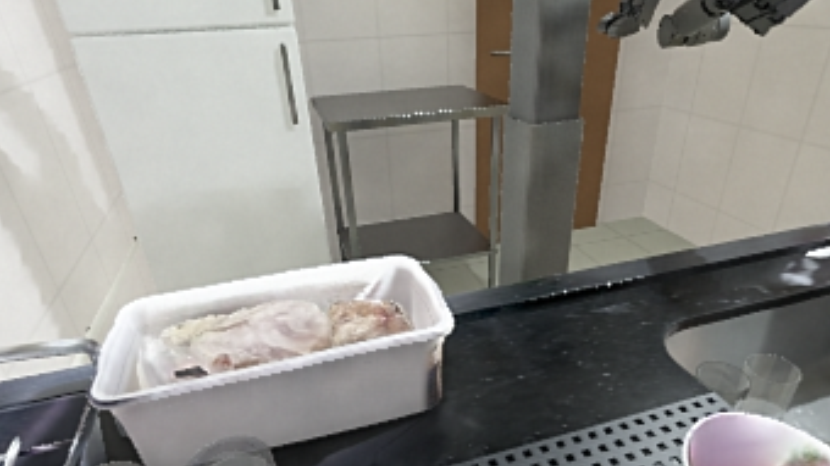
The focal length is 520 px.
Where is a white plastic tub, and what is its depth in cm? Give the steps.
Position in the image: (255, 401)
Opposite edges: (90, 400), (451, 316)
Span in pixels = √((451 − 90)² + (400 − 316)²) = 371 px
Physical span ≈ 32.4 cm
Distance from the camera = focal length × physical span / span in pixels = 520 × 32.4 / 371 = 45.4 cm
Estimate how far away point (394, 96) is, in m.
2.326
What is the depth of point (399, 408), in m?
0.539
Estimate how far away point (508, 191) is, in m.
1.257
